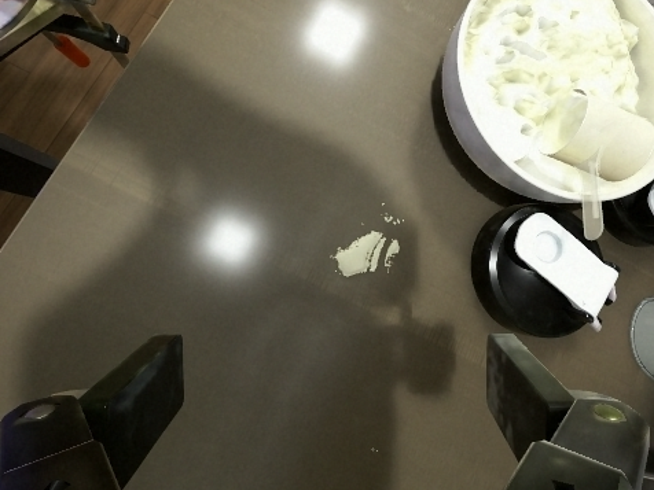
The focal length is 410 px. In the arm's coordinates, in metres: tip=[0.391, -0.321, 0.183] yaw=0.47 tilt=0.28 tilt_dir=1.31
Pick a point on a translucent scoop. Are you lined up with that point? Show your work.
Translucent scoop: pixel (602, 139)
Going straight down, the gripper lands at: (301, 300)
Error right in the picture ~ 0.171 m
Error up in the picture ~ 0.097 m
Picture right, in the arm's axes = (cos(yaw), sin(yaw)) = (cos(0.47), sin(0.47)) = (0.892, 0.453)
Picture up, in the arm's axes = (-sin(yaw), cos(yaw)) = (-0.453, 0.892)
Move = error right * picture right + error up * picture up = 0.171 * (0.892, 0.453) + 0.097 * (-0.453, 0.892) = (0.109, 0.164) m
Goal = tip + move = (0.391, -0.321) + (0.109, 0.164) = (0.500, -0.157) m
Length of the move = sqrt(0.109**2 + 0.164**2) = 0.197 m
Lined up (within 0.02 m)? 0.197 >= 0.02, so no
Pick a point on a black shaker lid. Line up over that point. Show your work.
Black shaker lid: pixel (558, 298)
Going straight down, the gripper lands at: (301, 300)
Error right in the picture ~ 0.165 m
Error up in the picture ~ 0.001 m
Picture right, in the arm's axes = (cos(yaw), sin(yaw)) = (cos(0.47), sin(0.47)) = (0.892, 0.453)
Picture up, in the arm's axes = (-sin(yaw), cos(yaw)) = (-0.453, 0.892)
Move = error right * picture right + error up * picture up = 0.165 * (0.892, 0.453) + 0.001 * (-0.453, 0.892) = (0.147, 0.076) m
Goal = tip + move = (0.391, -0.321) + (0.147, 0.076) = (0.538, -0.245) m
Length of the move = sqrt(0.147**2 + 0.076**2) = 0.165 m
Lined up before moving (within 0.02 m)? 0.165 >= 0.02, so no
